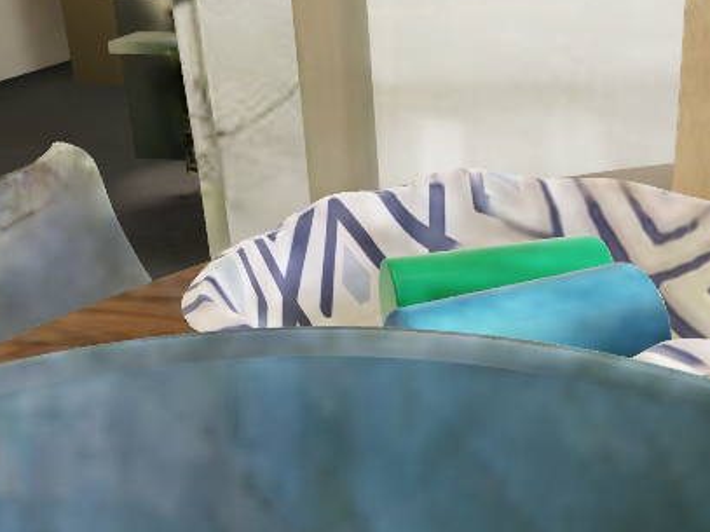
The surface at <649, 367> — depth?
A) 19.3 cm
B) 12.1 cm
B
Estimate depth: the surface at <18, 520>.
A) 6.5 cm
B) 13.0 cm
B
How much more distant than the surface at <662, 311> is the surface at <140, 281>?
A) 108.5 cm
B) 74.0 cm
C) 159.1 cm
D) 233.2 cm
C
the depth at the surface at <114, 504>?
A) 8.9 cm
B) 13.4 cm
B
